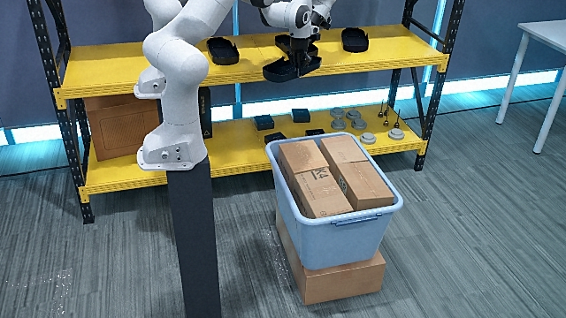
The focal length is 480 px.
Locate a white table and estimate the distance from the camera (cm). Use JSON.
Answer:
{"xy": [550, 35], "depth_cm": 289.4}

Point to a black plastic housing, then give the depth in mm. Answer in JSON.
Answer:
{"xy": [271, 72], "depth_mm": 2081}

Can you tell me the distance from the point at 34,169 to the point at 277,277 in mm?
1684

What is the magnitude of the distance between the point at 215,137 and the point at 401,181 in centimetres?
113.9

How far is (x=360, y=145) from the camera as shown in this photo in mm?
2210

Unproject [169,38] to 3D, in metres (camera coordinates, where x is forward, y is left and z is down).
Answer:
(1.357, 0.322, -0.342)

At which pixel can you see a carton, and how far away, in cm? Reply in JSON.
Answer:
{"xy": [306, 280], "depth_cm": 200.1}

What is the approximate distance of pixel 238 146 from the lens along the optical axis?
2.722 meters

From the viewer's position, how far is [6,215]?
8.296 ft

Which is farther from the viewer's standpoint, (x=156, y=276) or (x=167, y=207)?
(x=167, y=207)

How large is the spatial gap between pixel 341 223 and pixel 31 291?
55.82 inches

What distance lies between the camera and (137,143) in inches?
102.18

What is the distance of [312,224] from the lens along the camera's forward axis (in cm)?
177.2

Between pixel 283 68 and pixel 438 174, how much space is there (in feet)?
4.389

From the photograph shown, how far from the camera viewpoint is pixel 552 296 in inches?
85.39

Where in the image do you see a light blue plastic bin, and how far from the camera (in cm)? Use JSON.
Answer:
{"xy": [355, 232], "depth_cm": 190.7}

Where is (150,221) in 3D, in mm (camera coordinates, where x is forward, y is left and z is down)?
(2521, 696, 328)

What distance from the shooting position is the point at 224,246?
2383mm

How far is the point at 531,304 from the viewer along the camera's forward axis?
2.129m

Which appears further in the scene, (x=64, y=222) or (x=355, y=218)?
(x=64, y=222)

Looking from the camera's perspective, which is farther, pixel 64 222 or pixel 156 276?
pixel 64 222
